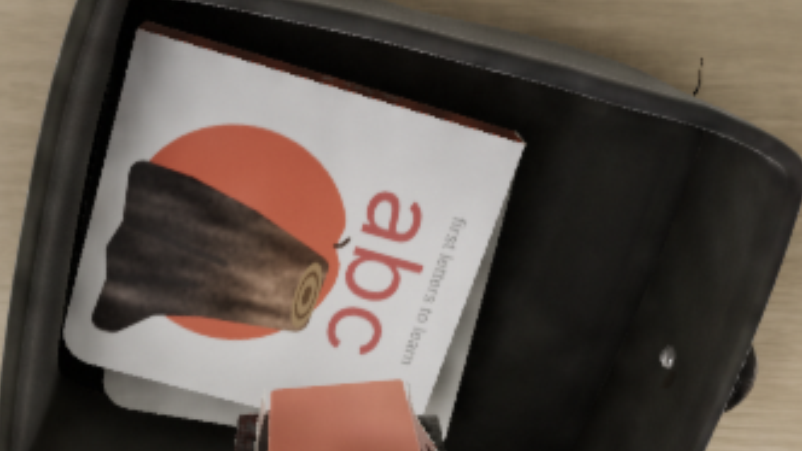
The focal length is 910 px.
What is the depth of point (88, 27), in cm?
18.8
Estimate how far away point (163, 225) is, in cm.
23.3
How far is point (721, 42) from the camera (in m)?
0.256
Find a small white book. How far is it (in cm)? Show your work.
Location: (218, 145)
Endpoints: (99, 186), (466, 296)
Apparent size = √((466 - 99)² + (296 - 186)²) = 383 px
Physical size ≈ 9.9 cm
Depth = focal length × physical size / apparent size = 910 × 9.9 / 383 = 23.5 cm
